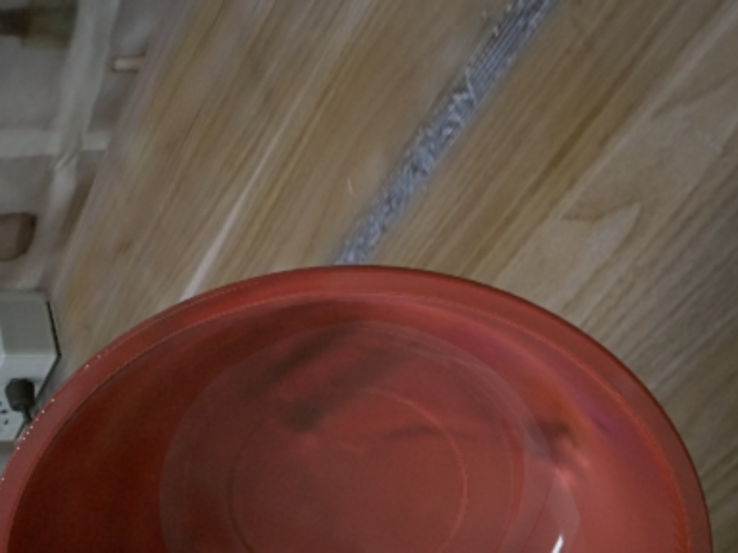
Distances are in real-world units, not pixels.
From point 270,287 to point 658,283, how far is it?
0.21 metres

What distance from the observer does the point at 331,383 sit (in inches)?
11.39

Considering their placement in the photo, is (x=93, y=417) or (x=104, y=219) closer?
(x=93, y=417)

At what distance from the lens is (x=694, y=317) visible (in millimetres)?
385

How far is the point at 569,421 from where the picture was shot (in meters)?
0.28

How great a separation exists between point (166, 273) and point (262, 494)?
0.46m

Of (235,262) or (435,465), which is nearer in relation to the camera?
(435,465)

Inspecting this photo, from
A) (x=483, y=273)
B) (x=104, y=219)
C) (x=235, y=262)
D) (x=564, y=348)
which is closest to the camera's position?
(x=564, y=348)

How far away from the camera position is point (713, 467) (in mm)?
378

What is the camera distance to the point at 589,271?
1.401ft

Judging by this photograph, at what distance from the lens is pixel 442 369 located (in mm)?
289

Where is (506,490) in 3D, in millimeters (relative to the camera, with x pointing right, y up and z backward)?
(37, -57, -303)

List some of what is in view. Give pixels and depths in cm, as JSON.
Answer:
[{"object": "white power socket box", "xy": [6, 367], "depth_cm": 89.8}]

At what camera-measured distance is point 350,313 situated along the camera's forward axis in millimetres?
277

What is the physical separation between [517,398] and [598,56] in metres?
0.18

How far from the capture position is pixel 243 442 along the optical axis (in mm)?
295

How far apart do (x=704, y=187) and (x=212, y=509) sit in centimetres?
19.7

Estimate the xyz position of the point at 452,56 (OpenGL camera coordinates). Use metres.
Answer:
(0.036, 0.096, -0.497)
